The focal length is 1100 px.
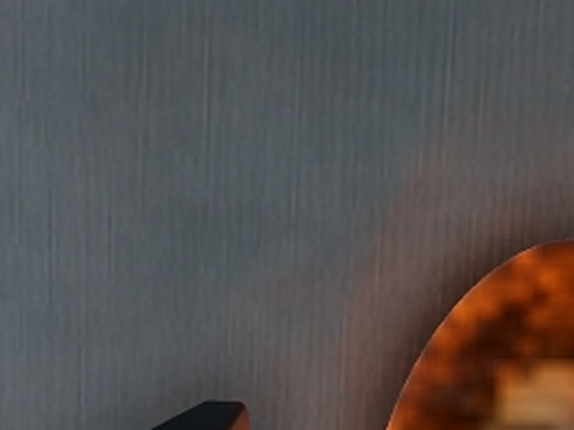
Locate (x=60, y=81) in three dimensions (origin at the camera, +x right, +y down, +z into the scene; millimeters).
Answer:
(-25, -15, 128)

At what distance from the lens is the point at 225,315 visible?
5.06 inches

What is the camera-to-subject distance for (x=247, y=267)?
0.128 meters

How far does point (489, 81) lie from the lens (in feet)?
0.397

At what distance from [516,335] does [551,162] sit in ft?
0.079

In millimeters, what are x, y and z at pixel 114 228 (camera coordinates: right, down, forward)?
(-20, 2, 129)

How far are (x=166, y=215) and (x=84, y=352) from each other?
1.9 centimetres

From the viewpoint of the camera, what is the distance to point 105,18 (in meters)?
0.126

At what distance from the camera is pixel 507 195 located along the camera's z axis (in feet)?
0.402

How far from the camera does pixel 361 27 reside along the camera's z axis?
0.122m

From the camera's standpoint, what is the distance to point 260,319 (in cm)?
12.8

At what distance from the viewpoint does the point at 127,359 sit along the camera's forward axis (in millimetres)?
131

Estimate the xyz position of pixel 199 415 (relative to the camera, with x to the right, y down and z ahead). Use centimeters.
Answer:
(-0.8, 1.8, 10.1)

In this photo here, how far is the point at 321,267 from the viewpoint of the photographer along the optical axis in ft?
0.415

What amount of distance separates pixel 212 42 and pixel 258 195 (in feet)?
0.058
